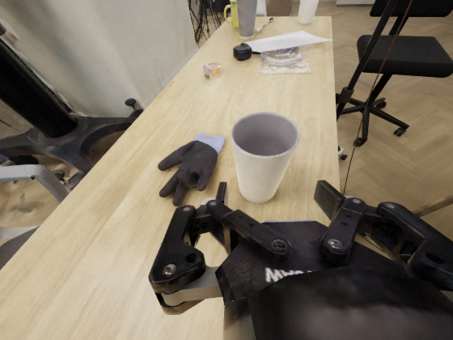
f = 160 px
Q: For the fingertips to meet the surface at x=298, y=123, what sideways, vertical and forward/back shift is required?
A: 0.115 m to the right, then 0.034 m up, then 0.279 m forward
Q: Compared with the jaws, is the surface at x=332, y=164 on the left or the right?
A: right
Q: How far laterally do the gripper fingers have to travel to be aligned with the black glove?
A: 0.123 m to the left
Q: Distance between end-effector fingertips and the white mug at x=257, y=154?
A: 0.123 m
Q: Along the approach vector, what's the offset from the TCP to the black glove?
A: 0.145 m
